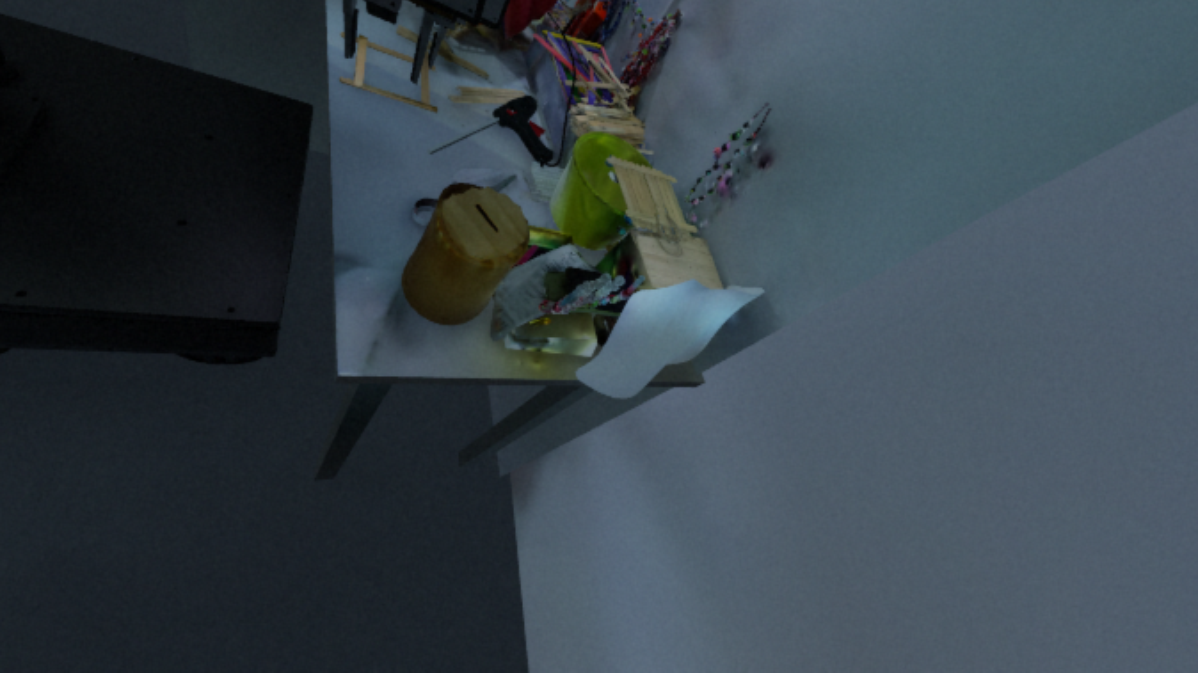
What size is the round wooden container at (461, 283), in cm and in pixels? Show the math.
Physical size ≈ 14.3 cm
Opposite edges: (434, 322), (497, 192)
Size in the image = √((497 - 434)² + (322 - 192)²) = 144 px
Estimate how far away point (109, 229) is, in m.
0.633
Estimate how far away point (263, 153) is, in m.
0.813
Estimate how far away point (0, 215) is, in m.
0.580
